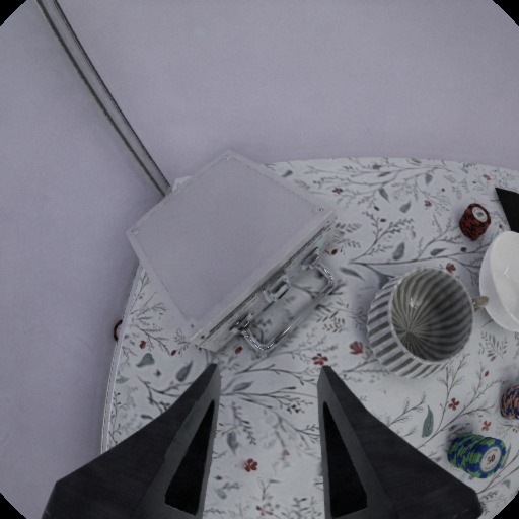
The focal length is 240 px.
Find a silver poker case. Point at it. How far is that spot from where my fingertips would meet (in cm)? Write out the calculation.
Where the fingertips would meet: pixel (269, 375), depth ≈ 9.2 cm
Silver poker case: pixel (205, 247), depth ≈ 25.4 cm
Forward = object depth − fingertip depth = 25.4 − 9.2 = 16.2 cm
Right of the fingertips ≈ -6.3 cm
Down from the fingertips ≈ -6.1 cm
Distance = √(forward² + right² + down²) = √(16.2² + (-6.3)² + (-6.1)²) = 18.4 cm
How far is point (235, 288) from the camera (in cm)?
22.1
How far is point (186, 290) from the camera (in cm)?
23.4
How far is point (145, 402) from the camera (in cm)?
24.2
